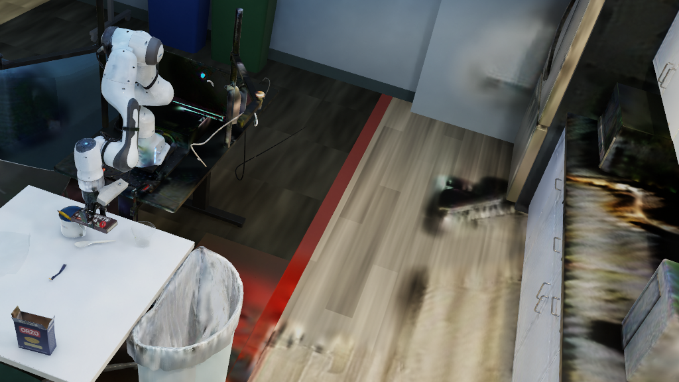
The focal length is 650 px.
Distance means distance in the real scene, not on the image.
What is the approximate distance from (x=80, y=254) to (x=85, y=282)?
0.15 m

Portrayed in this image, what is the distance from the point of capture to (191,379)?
2409 millimetres

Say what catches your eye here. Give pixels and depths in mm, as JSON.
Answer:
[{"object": "clear plastic container", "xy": [141, 243], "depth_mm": 2553}, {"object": "trash bin", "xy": [177, 340], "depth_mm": 2655}, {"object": "dark blue open box", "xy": [37, 334], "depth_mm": 2068}]

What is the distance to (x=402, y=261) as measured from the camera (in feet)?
12.63

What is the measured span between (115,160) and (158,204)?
447 millimetres

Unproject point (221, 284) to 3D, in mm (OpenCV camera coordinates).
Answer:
(-484, 386, 2682)

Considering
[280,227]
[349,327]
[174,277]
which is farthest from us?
[280,227]

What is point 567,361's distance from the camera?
2.34 m

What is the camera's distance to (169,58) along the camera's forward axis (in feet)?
10.11

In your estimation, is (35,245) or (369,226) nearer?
(35,245)

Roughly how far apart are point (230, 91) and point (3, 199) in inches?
46.86

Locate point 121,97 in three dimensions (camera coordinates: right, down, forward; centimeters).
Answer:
(-76.3, -32.7, 227.8)

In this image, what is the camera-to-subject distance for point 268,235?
3.83m

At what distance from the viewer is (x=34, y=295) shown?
2.30 m

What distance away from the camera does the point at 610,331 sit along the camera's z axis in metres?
2.50

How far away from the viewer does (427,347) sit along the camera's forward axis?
3.37 m

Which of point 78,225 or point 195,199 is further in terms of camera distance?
point 195,199

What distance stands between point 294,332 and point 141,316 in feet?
3.61
